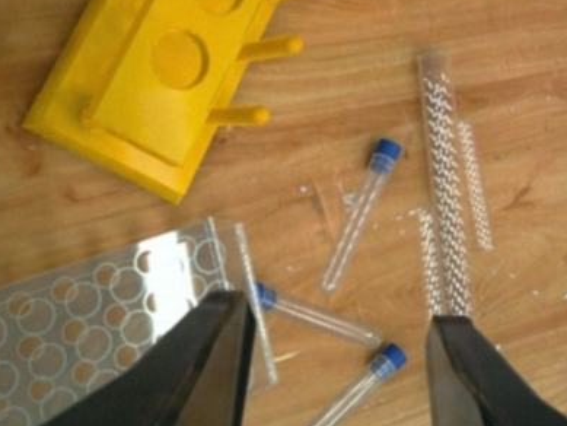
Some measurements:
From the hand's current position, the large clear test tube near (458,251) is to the right.
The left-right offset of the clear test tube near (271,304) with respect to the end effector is 3.5 cm to the left.
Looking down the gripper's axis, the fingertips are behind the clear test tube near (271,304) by 17.1 cm.
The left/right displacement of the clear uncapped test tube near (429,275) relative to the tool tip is 4.5 cm to the right.
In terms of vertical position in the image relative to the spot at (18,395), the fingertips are further up.
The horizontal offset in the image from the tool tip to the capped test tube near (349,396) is 0.3 cm to the right.
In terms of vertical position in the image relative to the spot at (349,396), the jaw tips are further up.
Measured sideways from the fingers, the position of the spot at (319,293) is 1.3 cm to the left.
